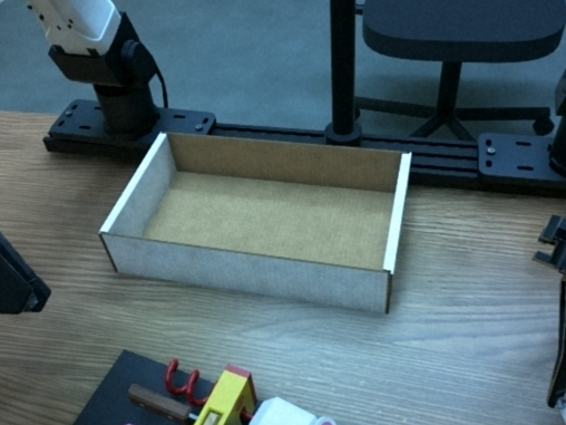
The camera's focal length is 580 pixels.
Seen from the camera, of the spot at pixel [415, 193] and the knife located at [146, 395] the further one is the spot at pixel [415, 193].
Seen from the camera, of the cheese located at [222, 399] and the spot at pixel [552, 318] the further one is the spot at pixel [552, 318].
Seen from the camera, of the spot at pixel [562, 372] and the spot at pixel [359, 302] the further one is the spot at pixel [359, 302].
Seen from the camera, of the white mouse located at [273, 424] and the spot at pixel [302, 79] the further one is the spot at pixel [302, 79].
